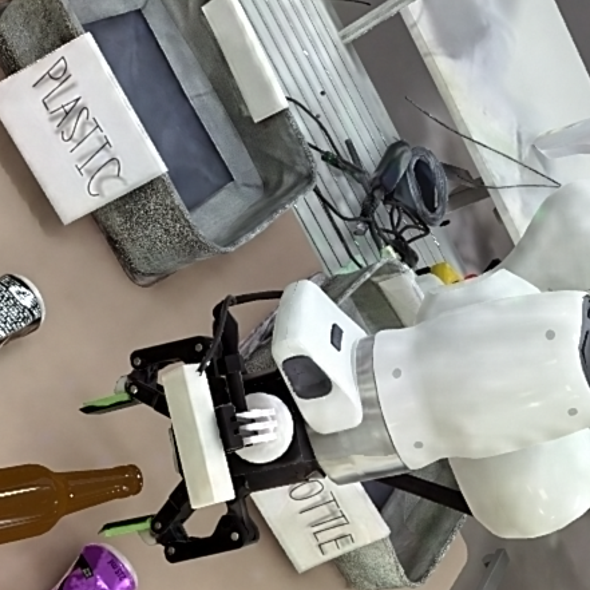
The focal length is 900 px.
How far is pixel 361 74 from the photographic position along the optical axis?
1.493 m

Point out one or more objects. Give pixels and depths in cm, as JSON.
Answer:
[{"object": "grey basket", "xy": [161, 233], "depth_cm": 77.8}, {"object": "white paper", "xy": [60, 92], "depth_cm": 72.9}]

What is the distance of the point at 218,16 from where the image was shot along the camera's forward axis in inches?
35.72

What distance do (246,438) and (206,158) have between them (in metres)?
0.495

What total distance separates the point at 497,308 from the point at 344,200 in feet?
2.808

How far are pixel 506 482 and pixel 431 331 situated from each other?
132mm

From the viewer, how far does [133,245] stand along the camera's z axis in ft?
2.614

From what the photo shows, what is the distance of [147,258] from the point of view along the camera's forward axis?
0.799 m

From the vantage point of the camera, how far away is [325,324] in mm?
532

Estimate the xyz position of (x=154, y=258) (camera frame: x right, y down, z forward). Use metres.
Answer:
(-0.125, -0.032, 0.795)

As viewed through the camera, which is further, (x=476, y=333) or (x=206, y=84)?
(x=206, y=84)

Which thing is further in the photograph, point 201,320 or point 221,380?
point 201,320

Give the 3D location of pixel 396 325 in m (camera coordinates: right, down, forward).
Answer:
(0.114, 0.034, 1.003)

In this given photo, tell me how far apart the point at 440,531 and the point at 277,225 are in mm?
376

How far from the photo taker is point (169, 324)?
0.845m

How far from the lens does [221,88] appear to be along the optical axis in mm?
949

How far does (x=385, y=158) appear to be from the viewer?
4.724 ft

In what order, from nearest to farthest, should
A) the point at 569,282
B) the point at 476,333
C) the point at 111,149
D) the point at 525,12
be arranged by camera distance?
1. the point at 476,333
2. the point at 111,149
3. the point at 569,282
4. the point at 525,12
